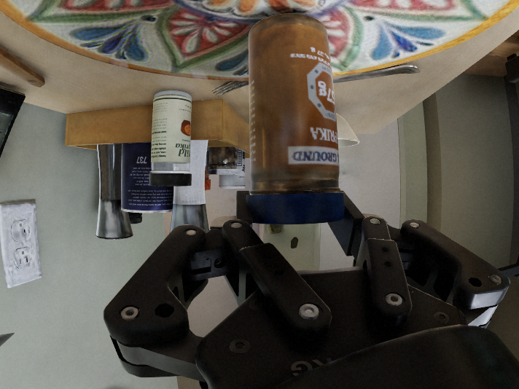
Operator: Determine, in the wrist camera frame, whether the TCP must shift up or down to point straight at the small metal utensil @ column 369, row 74.
[A] down [B] up
Robot: [B]
Operator: Determine whether the wooden container @ column 109, row 122 is positioned to the right of the gripper in the frame.
[A] Yes [B] No
Robot: [B]
Operator: Measure the sideways offset of the small metal utensil @ column 369, row 74 from the jaws.
[A] left: 3.6 inches [B] right: 3.6 inches
Robot: [B]
Operator: need to line up on the small light jar @ column 178, row 135, how much each way
[A] right: 3.7 inches, up: 0.1 inches [B] left: 3.7 inches, up: 0.1 inches
Robot: [B]
